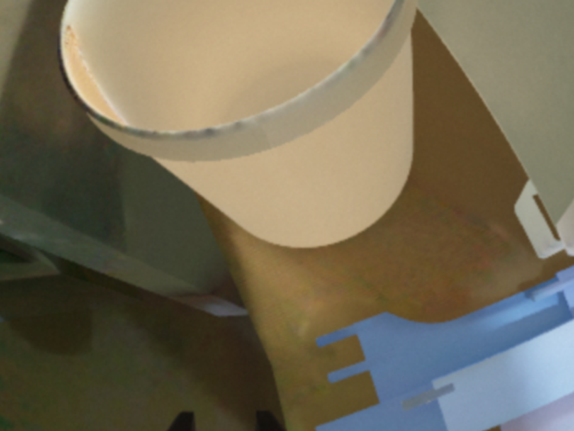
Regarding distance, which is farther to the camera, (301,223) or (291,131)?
(301,223)

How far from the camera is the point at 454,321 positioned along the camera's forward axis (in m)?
0.213

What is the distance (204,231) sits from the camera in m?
0.623

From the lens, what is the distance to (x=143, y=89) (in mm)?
203

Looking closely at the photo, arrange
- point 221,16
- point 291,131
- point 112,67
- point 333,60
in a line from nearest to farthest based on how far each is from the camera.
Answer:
1. point 291,131
2. point 112,67
3. point 221,16
4. point 333,60

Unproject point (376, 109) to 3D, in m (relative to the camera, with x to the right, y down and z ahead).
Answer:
(0.027, -0.032, 0.148)

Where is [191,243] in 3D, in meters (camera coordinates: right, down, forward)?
(-0.114, 0.033, 0.589)

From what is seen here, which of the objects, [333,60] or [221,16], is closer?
[221,16]

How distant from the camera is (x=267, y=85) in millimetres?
276

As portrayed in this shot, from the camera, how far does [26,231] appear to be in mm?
384

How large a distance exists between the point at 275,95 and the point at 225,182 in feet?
0.415

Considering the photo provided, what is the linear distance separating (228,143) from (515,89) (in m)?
0.100

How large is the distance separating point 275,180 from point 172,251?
1.350 feet

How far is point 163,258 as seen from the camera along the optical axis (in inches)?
20.86

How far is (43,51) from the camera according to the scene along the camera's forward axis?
326 millimetres

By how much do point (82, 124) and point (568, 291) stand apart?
360 millimetres

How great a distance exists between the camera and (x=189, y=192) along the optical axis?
573 mm

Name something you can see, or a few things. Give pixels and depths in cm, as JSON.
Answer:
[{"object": "small white bucket", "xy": [226, 27], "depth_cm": 23.5}, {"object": "louver strip", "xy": [561, 374], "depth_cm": 18.5}]
